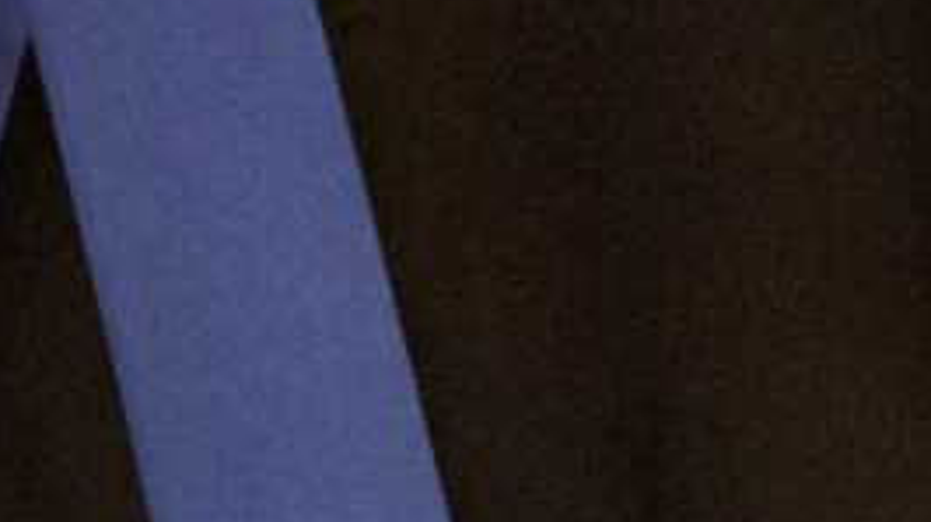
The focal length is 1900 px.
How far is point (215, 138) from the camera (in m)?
0.124
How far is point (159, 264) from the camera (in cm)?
12.3
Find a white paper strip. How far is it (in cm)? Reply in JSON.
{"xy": [323, 439], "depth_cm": 12.2}
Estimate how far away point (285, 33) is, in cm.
12.5
